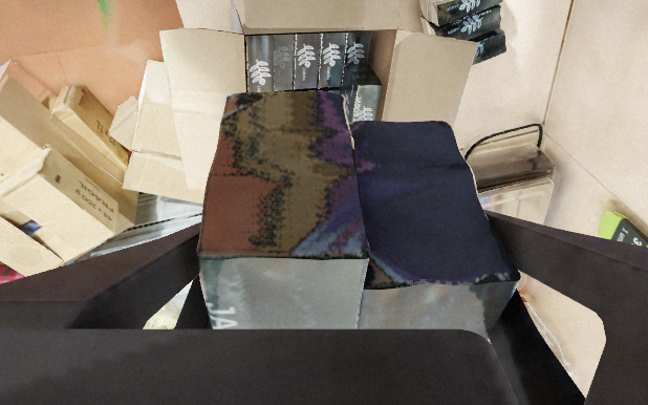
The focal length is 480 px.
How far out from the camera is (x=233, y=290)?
0.335 feet

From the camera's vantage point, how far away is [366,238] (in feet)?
0.325

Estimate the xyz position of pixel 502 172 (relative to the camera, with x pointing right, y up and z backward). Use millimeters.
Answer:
(333, 56, -896)

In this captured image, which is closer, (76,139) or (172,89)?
(172,89)

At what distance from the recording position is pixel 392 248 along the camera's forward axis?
0.366ft

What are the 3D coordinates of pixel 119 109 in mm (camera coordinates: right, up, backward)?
(-629, 285, -1452)

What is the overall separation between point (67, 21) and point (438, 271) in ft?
5.357

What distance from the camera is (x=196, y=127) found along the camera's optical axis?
2.025ft

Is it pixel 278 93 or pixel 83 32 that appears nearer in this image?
pixel 278 93

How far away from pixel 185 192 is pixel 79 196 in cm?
35.9

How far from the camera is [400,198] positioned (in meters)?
0.124

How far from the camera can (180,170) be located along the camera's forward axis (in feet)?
5.130

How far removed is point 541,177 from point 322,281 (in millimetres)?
918

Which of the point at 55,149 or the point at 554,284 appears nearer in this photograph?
the point at 554,284

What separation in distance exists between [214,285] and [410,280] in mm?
42

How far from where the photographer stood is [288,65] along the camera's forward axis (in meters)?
0.658

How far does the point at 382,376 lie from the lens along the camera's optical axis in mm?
53
